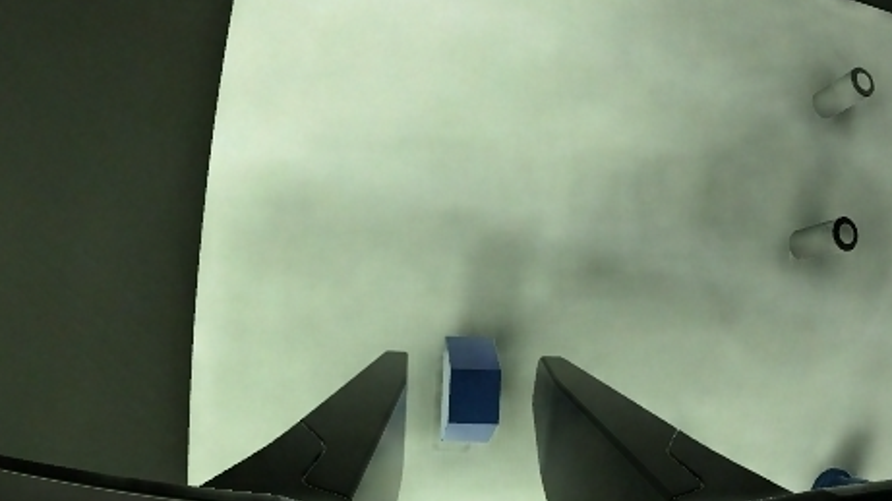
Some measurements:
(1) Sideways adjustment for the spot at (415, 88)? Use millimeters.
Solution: 11 mm left
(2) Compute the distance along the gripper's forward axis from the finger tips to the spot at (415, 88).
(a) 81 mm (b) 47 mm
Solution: (b)
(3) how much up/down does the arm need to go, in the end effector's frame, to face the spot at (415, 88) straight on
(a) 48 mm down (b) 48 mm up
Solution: (b)
